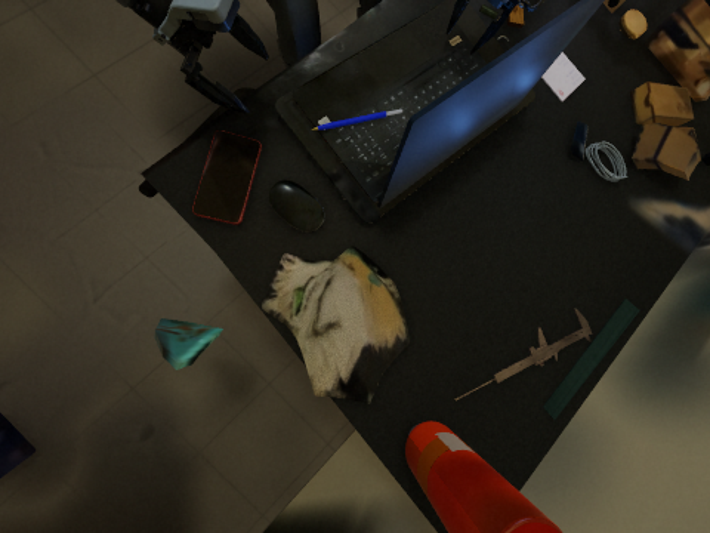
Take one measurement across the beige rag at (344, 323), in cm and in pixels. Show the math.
Actual size ≈ 23.4 cm
Edge pixels: (306, 259), (379, 380)
Size in pixels = √((379 − 306)² + (380 − 259)²) = 141 px
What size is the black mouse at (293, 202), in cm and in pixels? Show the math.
Actual size ≈ 9.8 cm
Edge pixels: (275, 184), (318, 227)
Size in pixels = √((318 − 275)² + (227 − 184)²) = 61 px
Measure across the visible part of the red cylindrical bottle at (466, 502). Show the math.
Actual size ≈ 7.9 cm
Edge pixels: (445, 526), (495, 470)
Size in pixels = √((495 − 445)² + (526 − 470)²) = 75 px
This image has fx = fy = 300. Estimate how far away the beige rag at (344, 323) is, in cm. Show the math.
Distance from the camera = focal length × actual size / size in pixels = 300 × 23.4 / 141 = 49.8 cm
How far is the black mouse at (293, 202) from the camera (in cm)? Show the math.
Distance from the camera = focal length × actual size / size in pixels = 300 × 9.8 / 61 = 48.2 cm
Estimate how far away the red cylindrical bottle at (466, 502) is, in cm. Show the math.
Distance from the camera = focal length × actual size / size in pixels = 300 × 7.9 / 75 = 31.6 cm
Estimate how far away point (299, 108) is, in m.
0.519
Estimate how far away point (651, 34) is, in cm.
70.4
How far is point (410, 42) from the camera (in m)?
0.557
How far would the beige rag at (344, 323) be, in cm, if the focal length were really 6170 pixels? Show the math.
Distance from the camera = focal length × actual size / size in pixels = 6170 × 23.4 / 141 = 1024.0 cm
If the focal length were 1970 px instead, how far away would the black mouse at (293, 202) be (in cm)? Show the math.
Distance from the camera = focal length × actual size / size in pixels = 1970 × 9.8 / 61 = 316.5 cm
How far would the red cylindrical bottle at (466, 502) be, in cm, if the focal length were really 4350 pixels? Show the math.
Distance from the camera = focal length × actual size / size in pixels = 4350 × 7.9 / 75 = 458.2 cm
